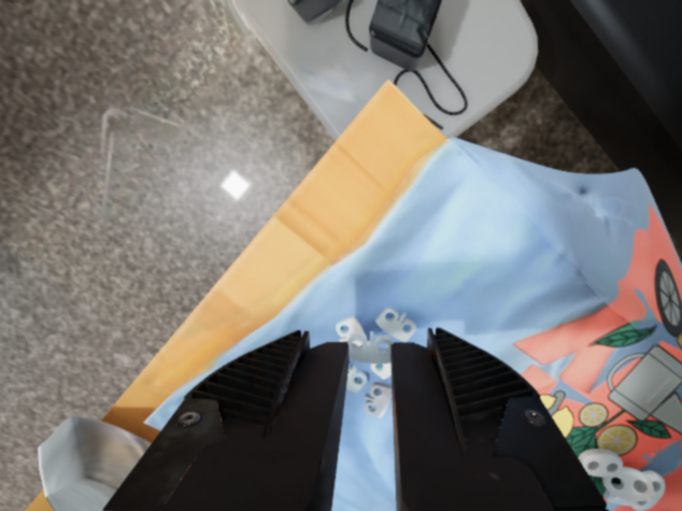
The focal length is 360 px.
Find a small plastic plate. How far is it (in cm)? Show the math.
Location: (363, 355)
Opposite edges: (370, 331), (370, 363)
Apparent size = 363 - 331 = 32 px
True size: about 1.3 cm
Depth = focal length * true size / apparent size = 360 * 1.3 / 32 = 14.6 cm
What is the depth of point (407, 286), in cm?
16.5
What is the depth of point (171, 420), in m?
0.087
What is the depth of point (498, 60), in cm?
36.9
